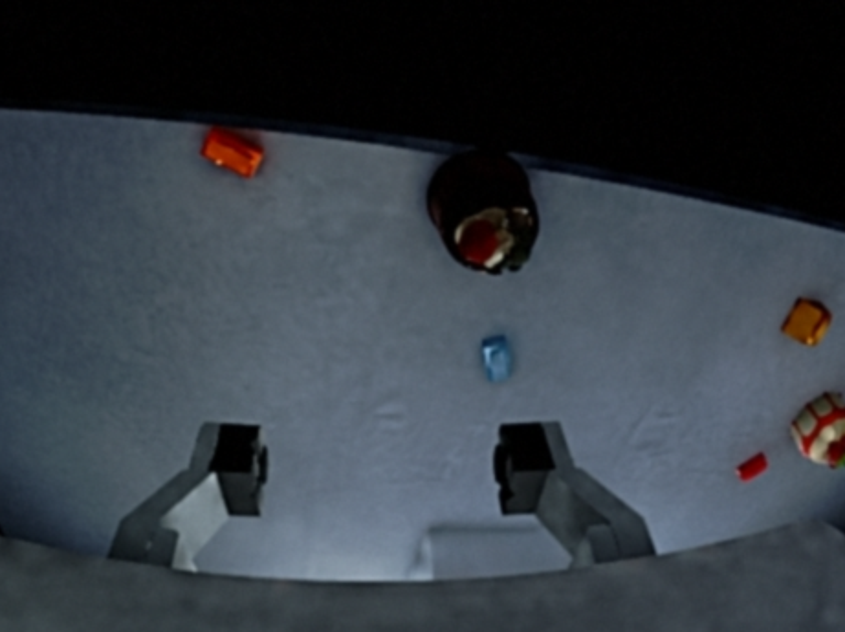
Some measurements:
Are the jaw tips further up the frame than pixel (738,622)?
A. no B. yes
B
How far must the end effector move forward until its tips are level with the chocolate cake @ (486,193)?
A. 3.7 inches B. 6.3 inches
B
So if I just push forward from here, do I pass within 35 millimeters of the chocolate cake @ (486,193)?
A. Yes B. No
B
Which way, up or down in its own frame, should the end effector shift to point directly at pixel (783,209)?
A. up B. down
B
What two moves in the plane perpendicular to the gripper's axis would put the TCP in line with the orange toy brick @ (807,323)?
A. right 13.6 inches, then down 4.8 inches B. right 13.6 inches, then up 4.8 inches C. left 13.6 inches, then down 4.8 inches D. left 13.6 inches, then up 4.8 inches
A
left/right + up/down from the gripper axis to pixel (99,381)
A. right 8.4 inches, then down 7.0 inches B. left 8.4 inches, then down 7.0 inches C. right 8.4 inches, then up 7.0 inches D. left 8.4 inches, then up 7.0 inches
B
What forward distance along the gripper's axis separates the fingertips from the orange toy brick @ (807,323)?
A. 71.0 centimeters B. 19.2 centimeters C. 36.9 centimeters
B
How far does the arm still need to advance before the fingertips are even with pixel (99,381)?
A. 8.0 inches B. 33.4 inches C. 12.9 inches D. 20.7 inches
A
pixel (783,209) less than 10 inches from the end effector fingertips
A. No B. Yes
A
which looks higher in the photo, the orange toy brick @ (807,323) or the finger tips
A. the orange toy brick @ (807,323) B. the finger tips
A
